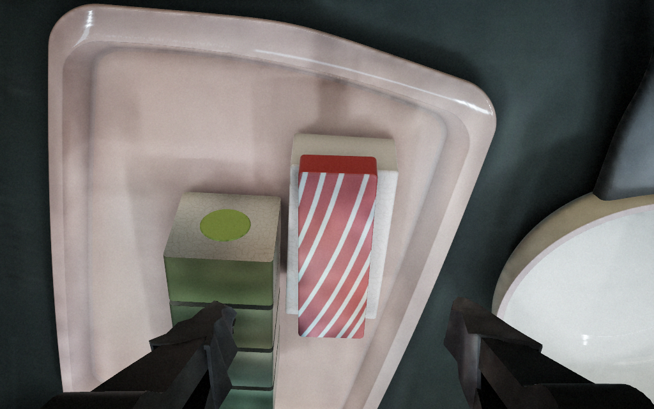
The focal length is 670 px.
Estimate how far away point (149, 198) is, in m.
0.261
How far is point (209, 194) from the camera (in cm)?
25.7
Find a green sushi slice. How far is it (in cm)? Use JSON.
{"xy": [241, 248], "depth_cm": 23.3}
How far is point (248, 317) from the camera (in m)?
0.246
